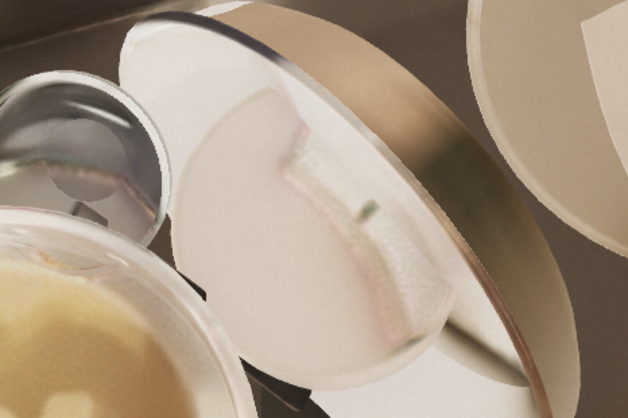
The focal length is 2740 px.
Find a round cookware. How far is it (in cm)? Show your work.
Position in the image: (349, 325)
Endpoints: (193, 149), (393, 374)
Size in pixels = √((393 − 193)² + (374 − 149)²) = 301 px
Actual size ≈ 10.6 cm
Depth = focal length × actual size / size in pixels = 2740 × 10.6 / 301 = 96.5 cm
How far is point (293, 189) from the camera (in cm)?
95.1
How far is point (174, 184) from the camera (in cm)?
99.0
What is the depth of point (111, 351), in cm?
89.1
